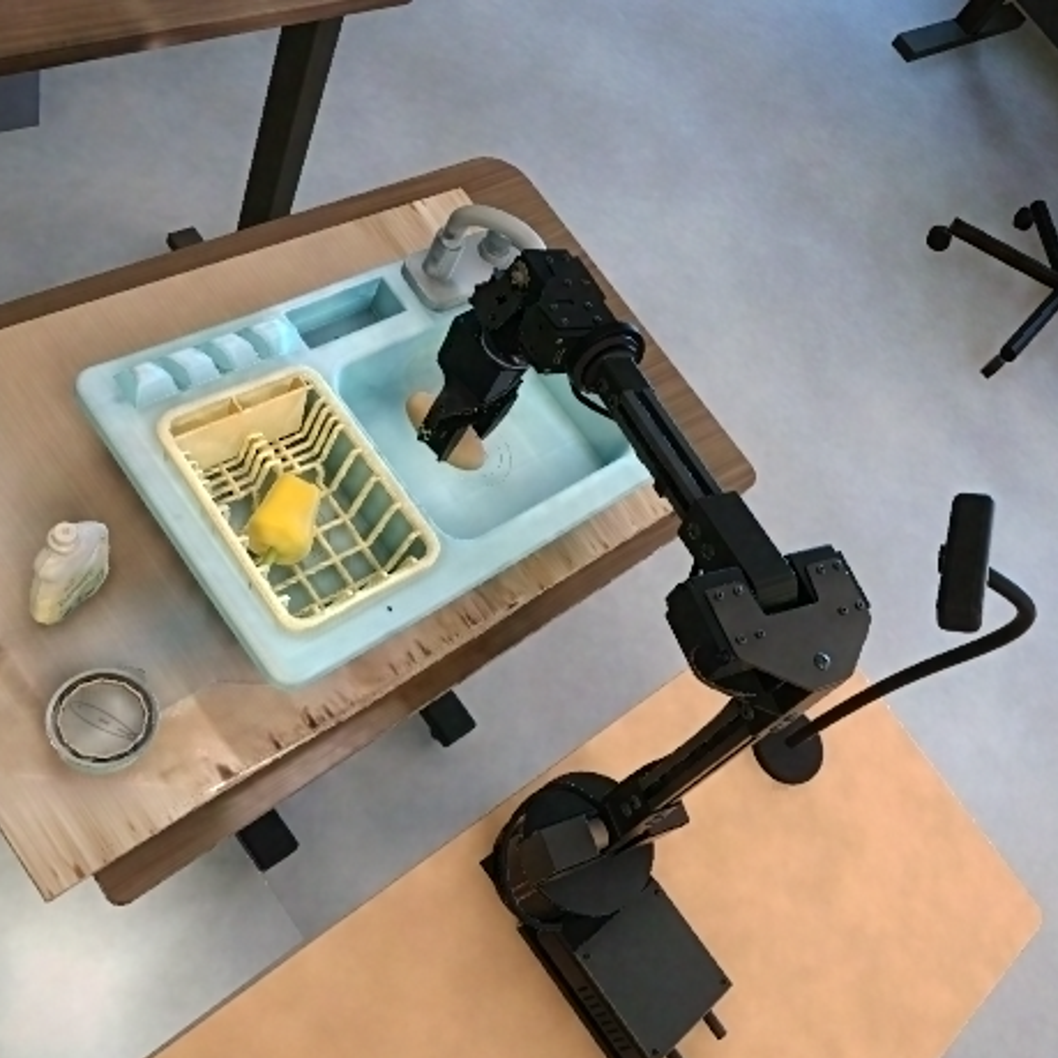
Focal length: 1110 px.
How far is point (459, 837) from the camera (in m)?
0.821
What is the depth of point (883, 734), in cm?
103.8
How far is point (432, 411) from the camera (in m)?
0.731
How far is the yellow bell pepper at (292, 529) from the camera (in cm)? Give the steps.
True size ≈ 4.4 cm
Edges: (259, 507), (313, 543)
Size in pixels = √((313 − 259)² + (543 − 507)²) = 65 px
Distance from the camera = focal length × true size ÷ size in pixels = 1110 × 4.4 ÷ 65 = 75.1 cm
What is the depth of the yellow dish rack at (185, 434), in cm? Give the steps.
True size ≈ 18.3 cm
Edges: (230, 387), (369, 599)
Size in pixels = √((369 − 230)² + (599 − 387)²) = 254 px
Distance from the camera = focal length × true size ÷ size in pixels = 1110 × 18.3 ÷ 254 = 80.0 cm
